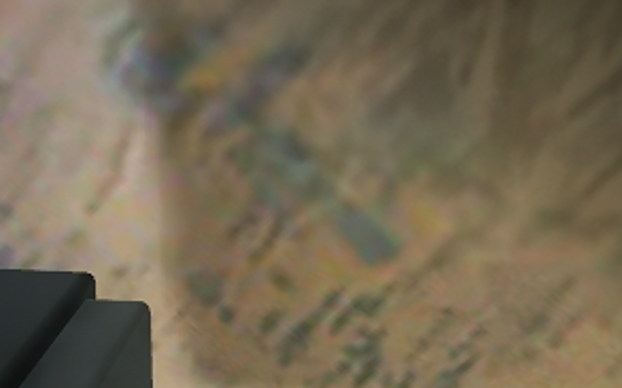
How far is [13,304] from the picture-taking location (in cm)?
6.0

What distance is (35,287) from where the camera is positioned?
0.206ft

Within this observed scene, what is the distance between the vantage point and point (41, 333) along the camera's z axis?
0.06 meters

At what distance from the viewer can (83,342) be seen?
5.8 centimetres

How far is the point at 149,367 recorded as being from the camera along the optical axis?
0.06 meters

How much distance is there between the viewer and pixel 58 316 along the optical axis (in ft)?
0.20

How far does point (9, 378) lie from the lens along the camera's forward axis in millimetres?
53
